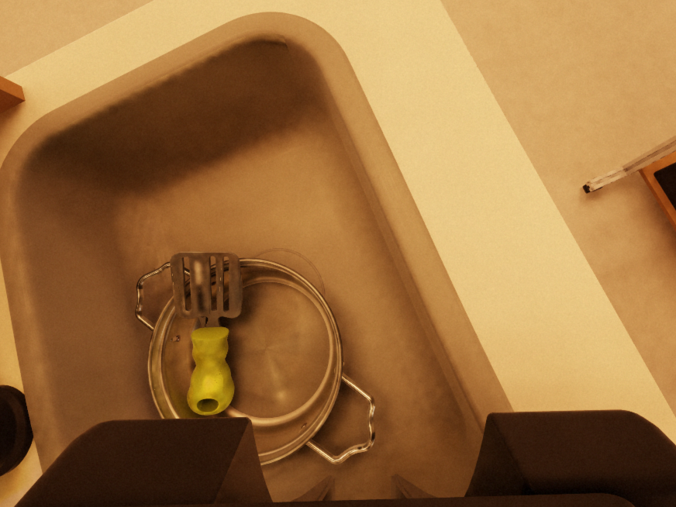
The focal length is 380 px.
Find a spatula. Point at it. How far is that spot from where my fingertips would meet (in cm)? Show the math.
Where the fingertips would meet: at (363, 485), depth ≈ 13.5 cm
Spatula: at (216, 391), depth ≈ 19.3 cm
Ahead = object depth − fingertip depth = 19.3 − 13.5 = 5.8 cm
Right of the fingertips ≈ -7.6 cm
Down from the fingertips ≈ -0.8 cm
Distance = √(ahead² + right² + down²) = √(5.8² + (-7.6)² + (-0.8)²) = 9.6 cm
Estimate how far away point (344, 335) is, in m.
0.211
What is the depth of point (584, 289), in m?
0.138
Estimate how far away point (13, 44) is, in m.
1.083
